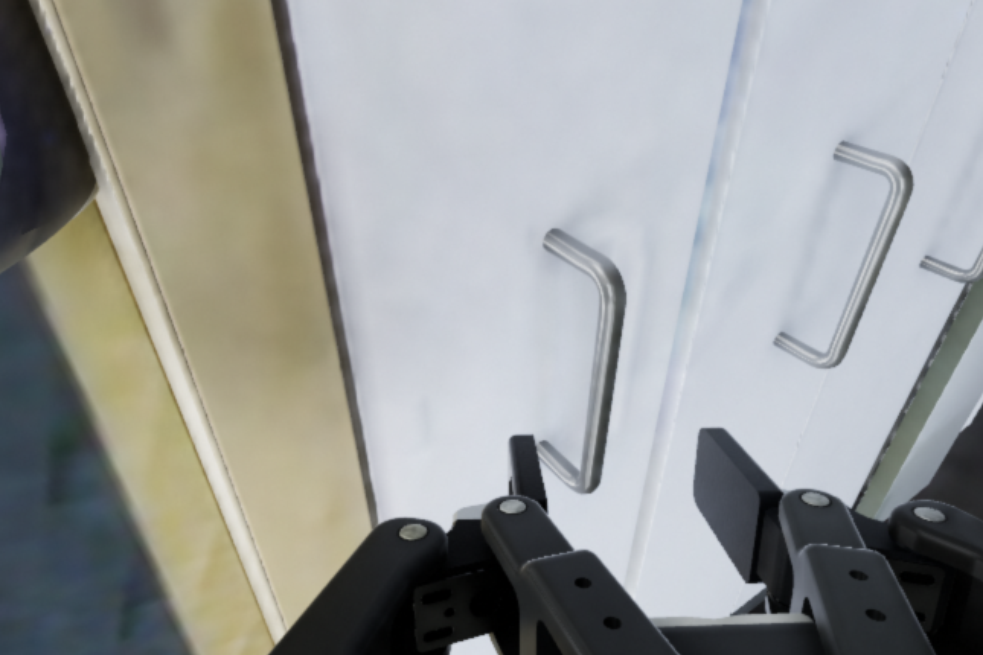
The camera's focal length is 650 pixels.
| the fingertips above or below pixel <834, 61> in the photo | Below. |
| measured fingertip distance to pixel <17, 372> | 191 mm. |
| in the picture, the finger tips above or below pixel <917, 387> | Below. |
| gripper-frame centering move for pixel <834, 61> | Right: 103 mm, then up: 111 mm. |
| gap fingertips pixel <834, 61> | 190 mm. |
